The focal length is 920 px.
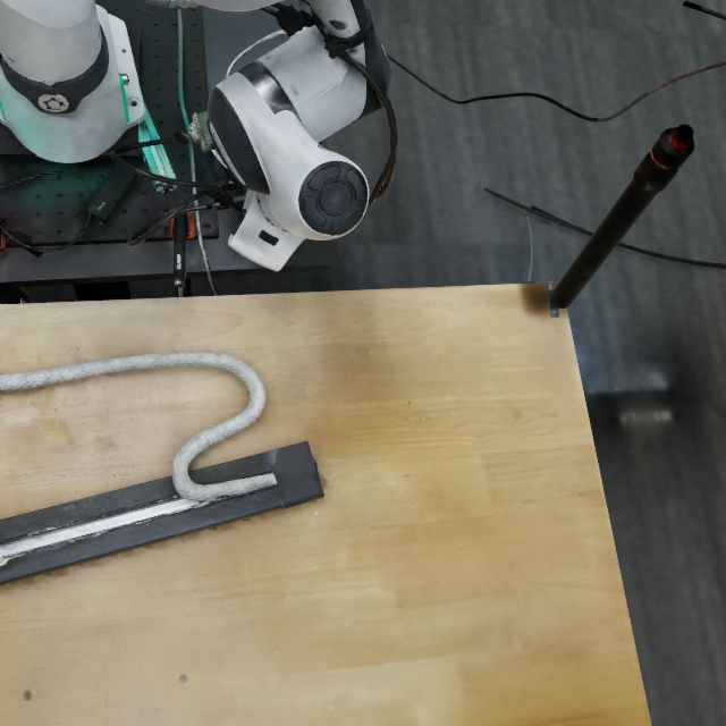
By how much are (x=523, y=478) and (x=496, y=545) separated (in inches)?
3.56

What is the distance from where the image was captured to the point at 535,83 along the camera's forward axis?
88.70 inches

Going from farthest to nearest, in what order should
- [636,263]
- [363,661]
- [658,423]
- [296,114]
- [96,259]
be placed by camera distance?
[636,263]
[658,423]
[96,259]
[363,661]
[296,114]

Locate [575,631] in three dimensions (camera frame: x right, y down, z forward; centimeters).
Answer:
(24.7, 31.1, 106.9)

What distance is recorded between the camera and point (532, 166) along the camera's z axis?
2.169 metres

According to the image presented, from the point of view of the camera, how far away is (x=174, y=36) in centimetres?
123.9

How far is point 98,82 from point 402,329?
46.1 centimetres

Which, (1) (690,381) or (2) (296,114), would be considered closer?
(2) (296,114)

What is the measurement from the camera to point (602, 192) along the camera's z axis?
7.132ft

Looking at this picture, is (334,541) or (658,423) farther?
(658,423)

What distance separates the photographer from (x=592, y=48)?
7.604 feet

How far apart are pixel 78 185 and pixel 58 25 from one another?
0.255m

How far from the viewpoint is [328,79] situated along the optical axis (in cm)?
84.6

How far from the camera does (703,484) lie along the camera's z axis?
195.8 cm

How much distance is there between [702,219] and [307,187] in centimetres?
161.8

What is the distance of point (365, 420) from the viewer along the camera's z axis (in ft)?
3.671

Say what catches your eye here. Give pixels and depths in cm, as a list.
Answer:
- black rectangular adapter [104, 196]: 113.1 cm
- black channel bar [39, 541]: 101.0 cm
- rope [188, 454]: 104.3 cm

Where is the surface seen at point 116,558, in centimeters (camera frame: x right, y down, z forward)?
(-27.3, 21.7, 102.1)
